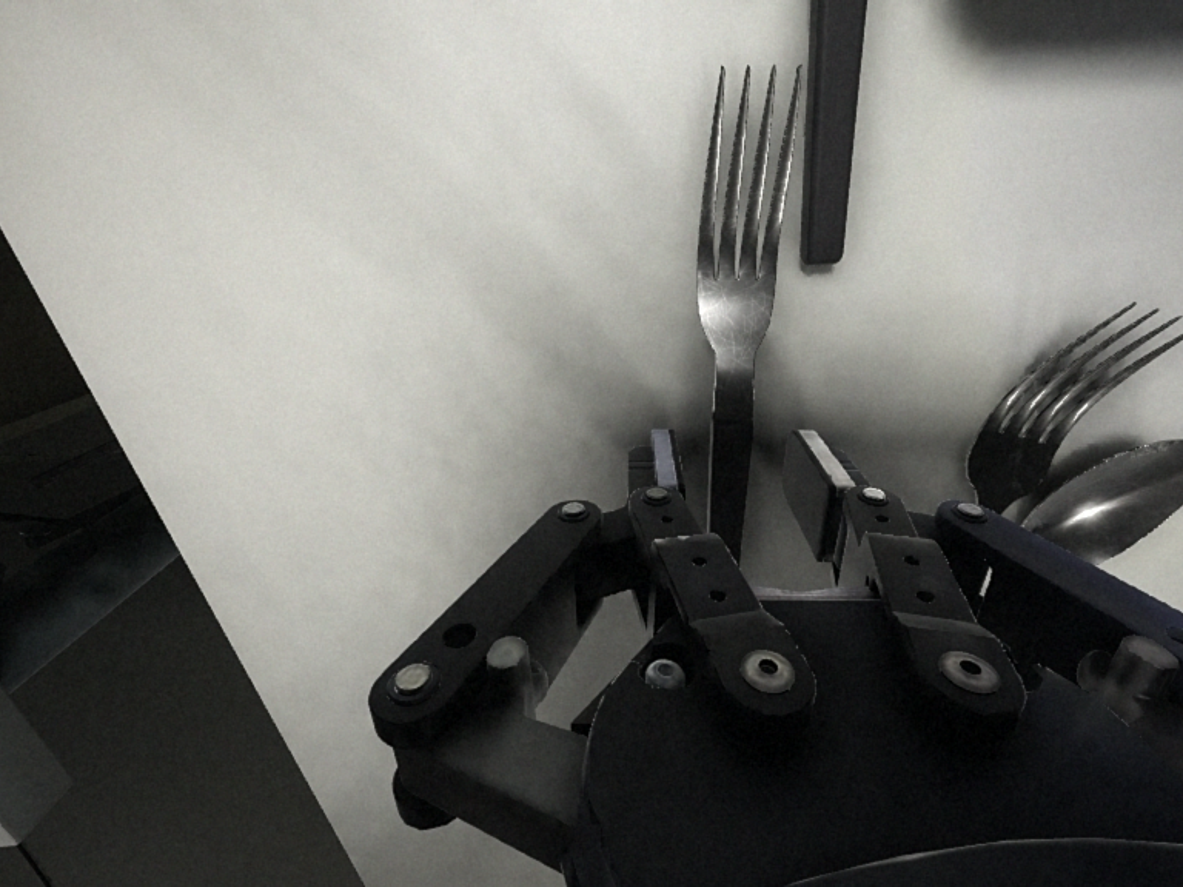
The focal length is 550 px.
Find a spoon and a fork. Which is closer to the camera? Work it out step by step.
Spoon: pixel (1119, 507), depth ≈ 17.2 cm
Fork: pixel (724, 316), depth ≈ 14.9 cm
Comparison: 14.9 < 17.2
Closer: fork
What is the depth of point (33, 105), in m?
0.132
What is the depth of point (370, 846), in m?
0.256
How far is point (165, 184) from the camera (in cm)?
14.0
